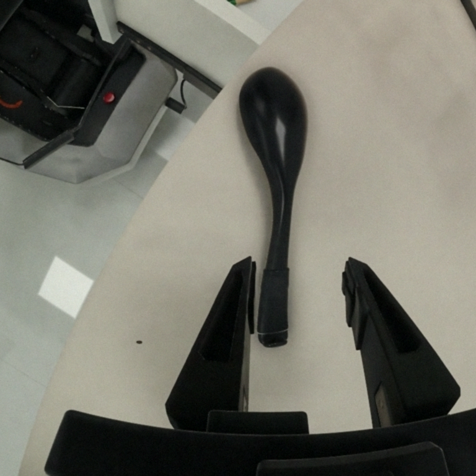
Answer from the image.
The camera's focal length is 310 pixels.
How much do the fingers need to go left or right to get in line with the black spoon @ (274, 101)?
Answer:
10 mm left.
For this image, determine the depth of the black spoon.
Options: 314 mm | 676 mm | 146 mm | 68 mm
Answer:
146 mm
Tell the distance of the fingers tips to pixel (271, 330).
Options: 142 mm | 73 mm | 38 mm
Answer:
73 mm
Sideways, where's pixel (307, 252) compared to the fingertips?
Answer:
11 mm right.
